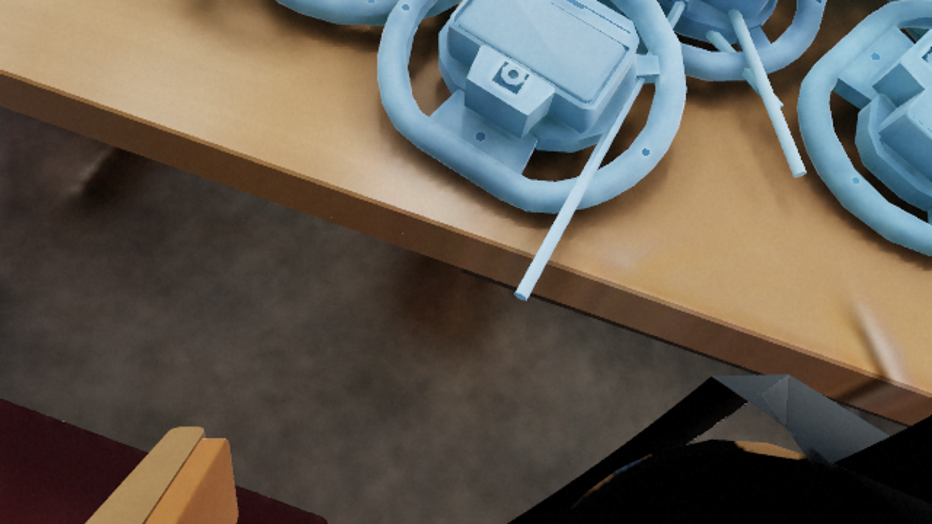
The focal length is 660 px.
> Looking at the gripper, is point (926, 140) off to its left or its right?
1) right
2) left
1) right
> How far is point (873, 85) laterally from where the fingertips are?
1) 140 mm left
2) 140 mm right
2) 140 mm right
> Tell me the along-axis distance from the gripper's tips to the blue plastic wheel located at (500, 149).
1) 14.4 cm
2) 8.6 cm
1) 14.4 cm
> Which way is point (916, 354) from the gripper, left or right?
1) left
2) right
2) right
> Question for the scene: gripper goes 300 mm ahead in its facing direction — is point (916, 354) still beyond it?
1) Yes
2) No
2) No
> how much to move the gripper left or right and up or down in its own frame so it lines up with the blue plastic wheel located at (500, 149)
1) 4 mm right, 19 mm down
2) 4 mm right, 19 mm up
2) 4 mm right, 19 mm up
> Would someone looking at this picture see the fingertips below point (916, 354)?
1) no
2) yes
2) yes
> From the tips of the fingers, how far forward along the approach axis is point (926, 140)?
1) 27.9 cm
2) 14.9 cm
2) 14.9 cm
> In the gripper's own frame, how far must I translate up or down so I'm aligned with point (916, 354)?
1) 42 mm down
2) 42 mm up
1) 42 mm down
